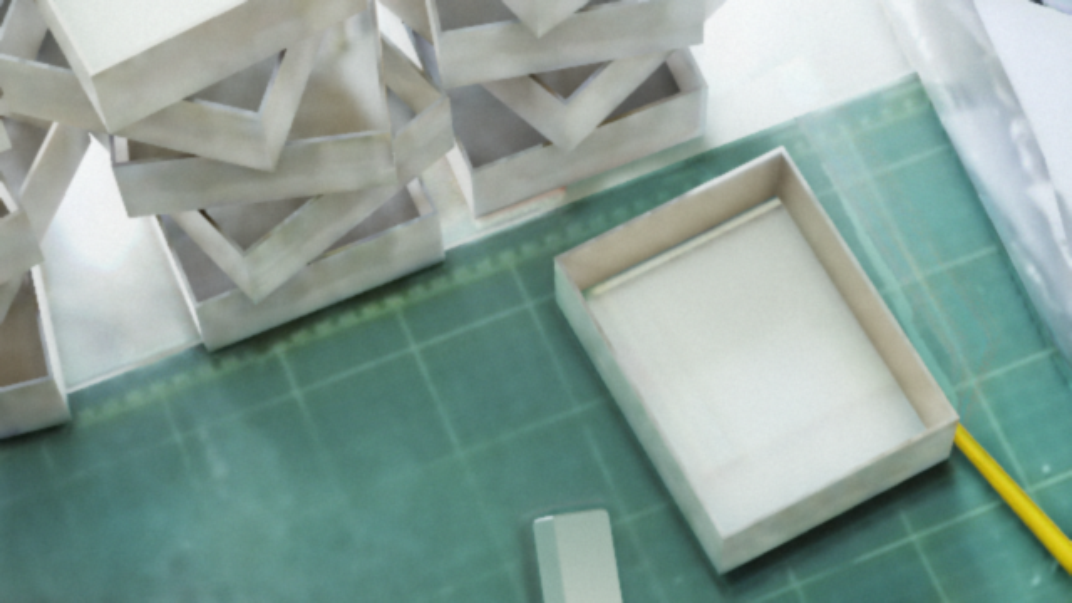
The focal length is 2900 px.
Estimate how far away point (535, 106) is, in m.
1.143
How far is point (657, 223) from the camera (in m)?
1.150
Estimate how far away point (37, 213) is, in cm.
112.8
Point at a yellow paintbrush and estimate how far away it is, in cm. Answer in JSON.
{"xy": [1056, 536], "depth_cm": 111.2}
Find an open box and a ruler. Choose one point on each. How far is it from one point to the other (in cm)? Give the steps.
Open box: at (742, 449), depth: about 113.7 cm
Ruler: at (566, 555), depth: about 112.0 cm
Offset in the image plane: about 8.0 cm
Depth offset = 113.7 - 112.0 = 1.7 cm
Straight-line distance = sqrt(offset in the image plane^2 + depth offset^2) = sqrt(8.0^2 + 1.7^2) = 8.2 cm
